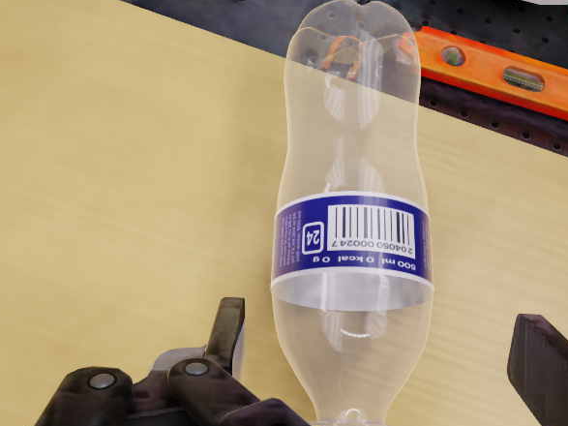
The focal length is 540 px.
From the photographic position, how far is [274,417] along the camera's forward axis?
9.3 centimetres

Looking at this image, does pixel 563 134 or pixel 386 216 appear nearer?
pixel 386 216

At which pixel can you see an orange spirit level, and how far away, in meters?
[445, 53], 0.416 meters

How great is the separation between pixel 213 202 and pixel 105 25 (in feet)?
0.40

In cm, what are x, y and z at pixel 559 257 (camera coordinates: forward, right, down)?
(27.3, 13.9, 2.2)

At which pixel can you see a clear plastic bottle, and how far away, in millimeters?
[354, 246], 194 millimeters

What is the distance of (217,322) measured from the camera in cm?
13.9

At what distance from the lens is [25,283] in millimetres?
242

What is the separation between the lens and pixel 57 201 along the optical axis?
0.26 meters

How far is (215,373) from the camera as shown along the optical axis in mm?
113

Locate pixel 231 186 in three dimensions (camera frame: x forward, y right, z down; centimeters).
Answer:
(27.0, -2.6, -1.3)

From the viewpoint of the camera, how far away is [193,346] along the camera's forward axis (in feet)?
0.79

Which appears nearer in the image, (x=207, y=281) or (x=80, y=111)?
(x=207, y=281)

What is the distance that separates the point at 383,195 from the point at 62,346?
152 mm

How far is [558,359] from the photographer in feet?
0.44

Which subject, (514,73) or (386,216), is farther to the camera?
(514,73)

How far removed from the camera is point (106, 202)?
260 millimetres

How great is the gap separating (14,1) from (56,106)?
0.07 meters

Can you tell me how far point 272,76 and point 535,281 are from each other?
0.565ft
